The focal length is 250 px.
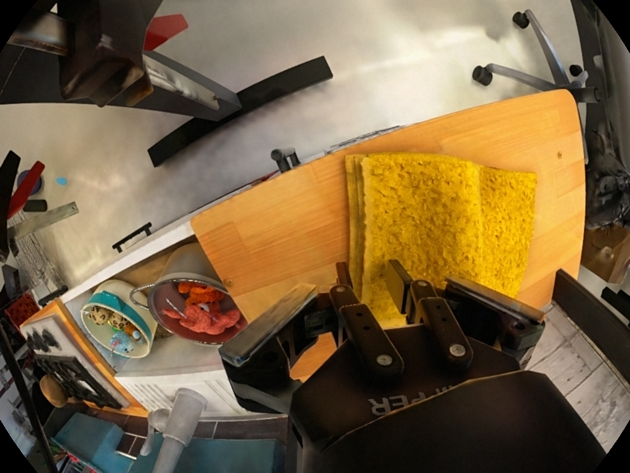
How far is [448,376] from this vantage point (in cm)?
6.3

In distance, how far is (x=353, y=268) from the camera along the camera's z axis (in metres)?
0.189

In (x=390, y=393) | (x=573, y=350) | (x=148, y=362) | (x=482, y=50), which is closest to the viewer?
(x=390, y=393)

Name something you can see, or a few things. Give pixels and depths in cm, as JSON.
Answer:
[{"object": "kitchen tap", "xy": [167, 456], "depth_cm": 17.5}, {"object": "blue planter box", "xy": [109, 428], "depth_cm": 25.9}, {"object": "blue orange plushie", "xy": [121, 342], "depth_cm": 27.1}, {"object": "pink plushie", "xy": [194, 316], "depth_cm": 25.2}]

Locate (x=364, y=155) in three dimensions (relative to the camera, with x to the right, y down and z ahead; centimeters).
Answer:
(3.2, -5.3, 15.6)

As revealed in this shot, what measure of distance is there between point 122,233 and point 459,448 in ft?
3.666

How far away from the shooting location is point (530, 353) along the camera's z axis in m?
0.073

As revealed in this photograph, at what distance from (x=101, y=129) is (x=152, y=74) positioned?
0.974 meters

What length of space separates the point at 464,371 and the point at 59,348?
568mm

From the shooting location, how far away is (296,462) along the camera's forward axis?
155 mm

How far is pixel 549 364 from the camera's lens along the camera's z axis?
6.15 inches

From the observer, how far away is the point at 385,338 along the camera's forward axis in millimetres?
78

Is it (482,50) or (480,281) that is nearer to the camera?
(480,281)

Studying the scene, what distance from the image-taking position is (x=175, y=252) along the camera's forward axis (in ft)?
0.895

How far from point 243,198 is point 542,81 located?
3.149ft

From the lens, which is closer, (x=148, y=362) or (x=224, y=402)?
(x=224, y=402)

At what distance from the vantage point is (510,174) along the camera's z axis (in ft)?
0.506

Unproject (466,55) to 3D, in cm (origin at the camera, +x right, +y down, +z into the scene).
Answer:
(49.9, -59.7, 57.1)
